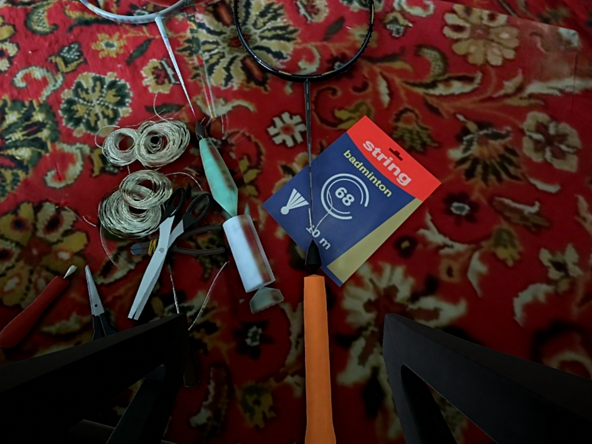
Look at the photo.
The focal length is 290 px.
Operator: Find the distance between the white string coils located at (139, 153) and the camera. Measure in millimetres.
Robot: It's roughly 326 mm from the lens.
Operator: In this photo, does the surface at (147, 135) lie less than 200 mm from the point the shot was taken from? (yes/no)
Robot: No.
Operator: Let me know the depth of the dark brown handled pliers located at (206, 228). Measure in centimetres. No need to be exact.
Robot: Estimated at 32 cm.
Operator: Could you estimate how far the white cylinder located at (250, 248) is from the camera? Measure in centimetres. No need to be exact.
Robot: Depth: 29 cm.
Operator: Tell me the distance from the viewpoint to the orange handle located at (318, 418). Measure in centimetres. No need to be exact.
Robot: 26 cm, roughly.
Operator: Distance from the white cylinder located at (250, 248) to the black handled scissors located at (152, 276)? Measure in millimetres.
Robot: Roughly 109 mm in a straight line.
